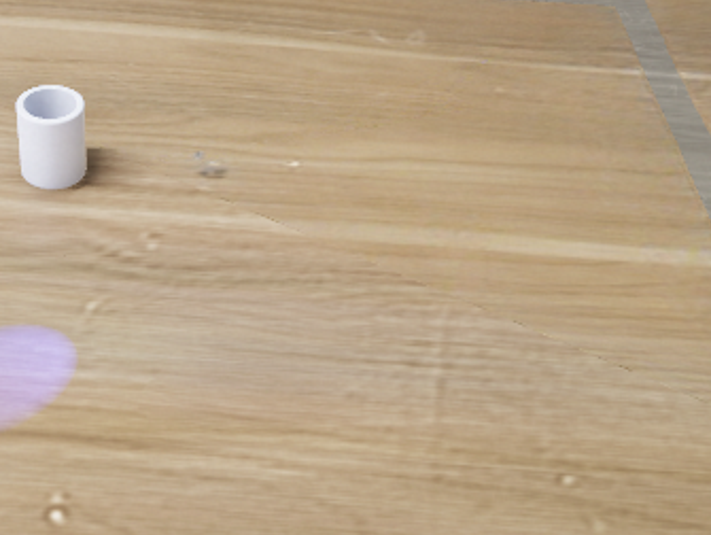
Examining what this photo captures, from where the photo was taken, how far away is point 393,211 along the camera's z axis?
1.861ft

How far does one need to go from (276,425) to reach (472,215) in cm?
17.6

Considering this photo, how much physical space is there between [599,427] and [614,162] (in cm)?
19.6

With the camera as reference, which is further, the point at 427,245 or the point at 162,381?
the point at 427,245

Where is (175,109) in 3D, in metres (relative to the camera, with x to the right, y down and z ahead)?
(-0.101, -0.089, 0.608)

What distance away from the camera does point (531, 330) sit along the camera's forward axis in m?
0.517

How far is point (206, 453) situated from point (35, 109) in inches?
8.26

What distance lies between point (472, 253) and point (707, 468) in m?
0.147

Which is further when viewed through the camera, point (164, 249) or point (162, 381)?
point (164, 249)

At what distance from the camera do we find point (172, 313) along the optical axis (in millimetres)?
492

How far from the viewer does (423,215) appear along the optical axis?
56.8cm

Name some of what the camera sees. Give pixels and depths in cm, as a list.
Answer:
- white connector (45, 166): 53.1 cm

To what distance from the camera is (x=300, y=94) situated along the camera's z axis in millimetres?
634

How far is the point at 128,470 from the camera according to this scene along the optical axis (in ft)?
1.400

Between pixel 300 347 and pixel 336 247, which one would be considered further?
pixel 336 247

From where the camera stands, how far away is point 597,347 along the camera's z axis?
51.5 centimetres

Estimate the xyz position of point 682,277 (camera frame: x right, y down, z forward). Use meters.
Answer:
(0.159, 0.004, 0.560)

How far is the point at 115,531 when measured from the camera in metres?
0.406
